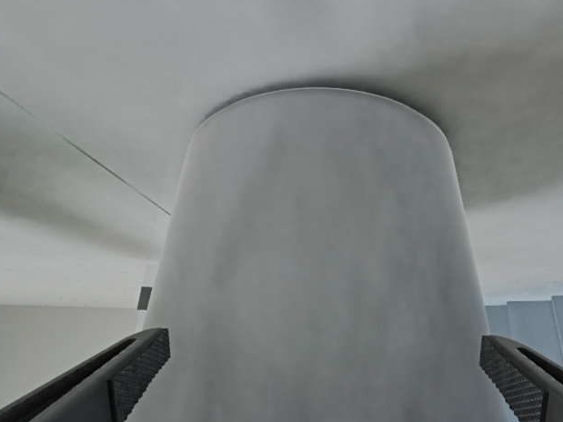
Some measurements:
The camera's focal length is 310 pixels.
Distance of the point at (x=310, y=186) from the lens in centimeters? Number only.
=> 12.9
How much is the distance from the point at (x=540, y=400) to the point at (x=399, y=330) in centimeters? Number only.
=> 4.9
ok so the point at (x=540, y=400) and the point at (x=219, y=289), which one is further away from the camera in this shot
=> point at (x=219, y=289)
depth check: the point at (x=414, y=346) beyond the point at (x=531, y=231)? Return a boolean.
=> False
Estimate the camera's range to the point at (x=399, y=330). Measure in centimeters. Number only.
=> 10.8
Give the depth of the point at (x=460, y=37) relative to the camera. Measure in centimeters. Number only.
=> 12.2
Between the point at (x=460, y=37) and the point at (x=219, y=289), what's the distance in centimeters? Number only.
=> 14.0
